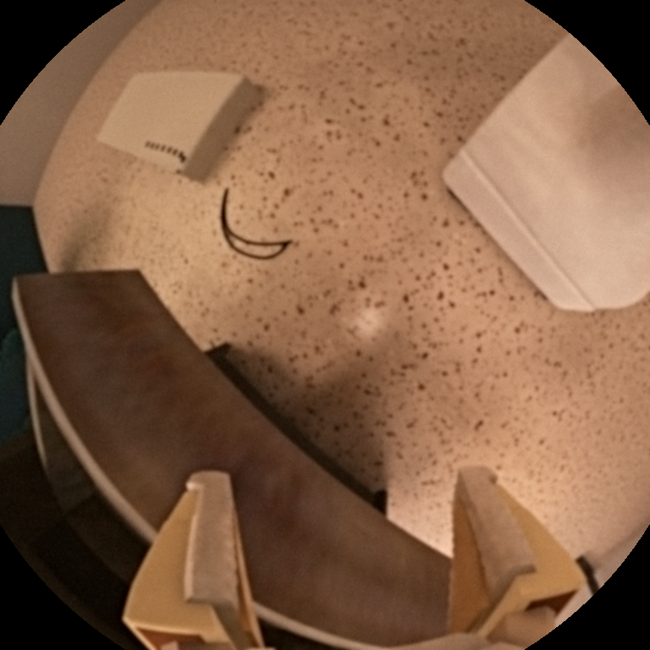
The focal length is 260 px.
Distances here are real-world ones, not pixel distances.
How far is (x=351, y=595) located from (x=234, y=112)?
0.821 meters

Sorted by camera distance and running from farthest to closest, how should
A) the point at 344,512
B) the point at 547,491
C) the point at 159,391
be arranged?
the point at 547,491 → the point at 344,512 → the point at 159,391

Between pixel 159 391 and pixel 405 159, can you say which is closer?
pixel 159 391

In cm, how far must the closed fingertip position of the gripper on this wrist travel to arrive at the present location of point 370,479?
60.2

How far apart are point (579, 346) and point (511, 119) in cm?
55.6

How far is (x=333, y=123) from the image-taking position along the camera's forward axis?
476 mm

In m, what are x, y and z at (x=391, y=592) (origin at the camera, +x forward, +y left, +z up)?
(0.114, -0.048, -0.193)

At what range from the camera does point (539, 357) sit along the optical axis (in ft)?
1.521

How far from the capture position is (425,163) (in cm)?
45.4

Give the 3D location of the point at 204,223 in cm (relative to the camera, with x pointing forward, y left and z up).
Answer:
(58.5, 30.6, 25.7)

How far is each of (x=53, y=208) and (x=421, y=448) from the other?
6.541 ft

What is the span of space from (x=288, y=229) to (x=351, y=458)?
1.869 feet

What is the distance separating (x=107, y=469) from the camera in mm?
77

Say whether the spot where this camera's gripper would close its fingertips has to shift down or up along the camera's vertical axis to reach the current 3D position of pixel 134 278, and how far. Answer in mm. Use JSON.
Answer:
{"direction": "up", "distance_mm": 126}

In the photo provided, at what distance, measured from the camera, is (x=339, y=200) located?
0.508 meters

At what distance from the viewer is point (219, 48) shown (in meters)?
0.476

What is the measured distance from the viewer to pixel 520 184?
249mm

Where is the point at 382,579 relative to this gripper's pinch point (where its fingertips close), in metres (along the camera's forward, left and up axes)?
(0.010, -0.031, -0.097)

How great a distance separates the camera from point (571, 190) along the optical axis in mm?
185

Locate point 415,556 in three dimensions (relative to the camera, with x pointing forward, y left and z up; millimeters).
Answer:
(160, -80, -206)

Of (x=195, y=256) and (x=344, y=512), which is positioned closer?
(x=344, y=512)

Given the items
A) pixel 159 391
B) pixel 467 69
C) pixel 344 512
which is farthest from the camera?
pixel 467 69

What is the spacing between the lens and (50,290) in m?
0.103

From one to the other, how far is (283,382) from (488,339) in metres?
0.479

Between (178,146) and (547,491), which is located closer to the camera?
(178,146)

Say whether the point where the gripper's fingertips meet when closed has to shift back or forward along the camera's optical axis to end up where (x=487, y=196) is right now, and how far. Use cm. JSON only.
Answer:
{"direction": "forward", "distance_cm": 21.5}

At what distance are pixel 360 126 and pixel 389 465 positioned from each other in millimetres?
811
